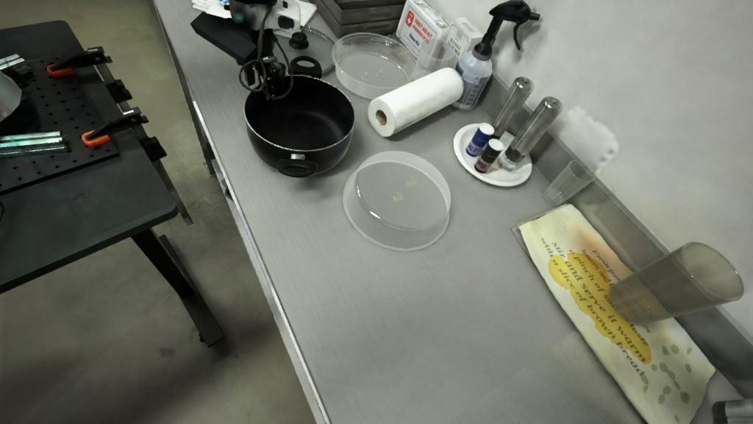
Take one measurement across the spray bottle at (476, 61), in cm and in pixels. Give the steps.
Real size ≈ 9.0 cm
Edges: (463, 55), (491, 69)
Size in the image = √((491 − 463)² + (69 − 55)²) = 31 px
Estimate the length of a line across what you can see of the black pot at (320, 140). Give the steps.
Real size ≈ 25.9 cm
Edges: (257, 155), (341, 91)
Size in the image = √((341 − 257)² + (155 − 91)²) = 106 px
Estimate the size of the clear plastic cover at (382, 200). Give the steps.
Real size ≈ 24.4 cm
Edges: (342, 200), (450, 200)
Size in the image = 450 − 342 = 108 px
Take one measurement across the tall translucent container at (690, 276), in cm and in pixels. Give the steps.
Real size ≈ 11.7 cm
Edges: (666, 254), (682, 314)
Size in the image = √((682 − 666)² + (314 − 254)²) = 62 px
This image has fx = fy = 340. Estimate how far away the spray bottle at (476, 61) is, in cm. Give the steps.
Depth = focal length × real size / size in the image = 340 × 9.0 / 31 = 98.7 cm
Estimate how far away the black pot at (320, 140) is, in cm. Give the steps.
Depth = focal length × real size / size in the image = 340 × 25.9 / 106 = 83.1 cm
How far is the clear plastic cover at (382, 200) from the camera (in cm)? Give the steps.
Depth = focal length × real size / size in the image = 340 × 24.4 / 108 = 76.8 cm
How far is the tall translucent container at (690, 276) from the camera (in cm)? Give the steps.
Depth = focal length × real size / size in the image = 340 × 11.7 / 62 = 64.2 cm
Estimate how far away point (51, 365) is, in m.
1.26
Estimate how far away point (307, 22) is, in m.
1.14
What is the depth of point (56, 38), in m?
0.75
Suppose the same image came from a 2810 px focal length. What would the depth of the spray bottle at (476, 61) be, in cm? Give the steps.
Depth = focal length × real size / size in the image = 2810 × 9.0 / 31 = 815.8 cm
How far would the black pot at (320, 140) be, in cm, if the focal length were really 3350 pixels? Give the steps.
Depth = focal length × real size / size in the image = 3350 × 25.9 / 106 = 818.5 cm
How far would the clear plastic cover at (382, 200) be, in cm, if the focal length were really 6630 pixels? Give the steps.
Depth = focal length × real size / size in the image = 6630 × 24.4 / 108 = 1497.9 cm
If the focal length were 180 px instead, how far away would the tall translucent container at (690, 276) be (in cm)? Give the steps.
Depth = focal length × real size / size in the image = 180 × 11.7 / 62 = 34.0 cm
